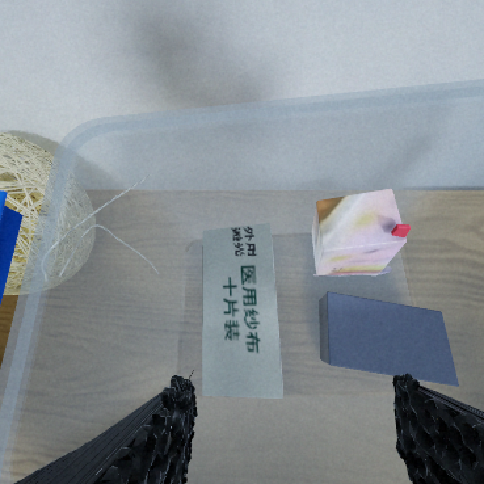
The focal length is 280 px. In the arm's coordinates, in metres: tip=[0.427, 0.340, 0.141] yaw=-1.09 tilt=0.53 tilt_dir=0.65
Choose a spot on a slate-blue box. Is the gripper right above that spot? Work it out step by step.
Slate-blue box: at (424, 349)
Going straight down, the gripper lands at: (285, 358)
Offset right in the picture: about 0.089 m
Offset up in the picture: about 0.009 m
Picture right, in the arm's axes = (cos(yaw), sin(yaw)) = (cos(-1.09), sin(-1.09)) = (0.462, -0.887)
Picture up, in the arm's axes = (-sin(yaw), cos(yaw)) = (0.887, 0.462)
Move = offset right * picture right + offset up * picture up = 0.089 * (0.462, -0.887) + 0.009 * (0.887, 0.462) = (0.049, -0.075) m
Target = tip + move = (0.427, 0.340) + (0.049, -0.075) = (0.476, 0.265) m
Length of the move = sqrt(0.049^2 + (-0.075)^2) = 0.090 m
Lined up (within 0.02 m)? 0.090 >= 0.02, so no
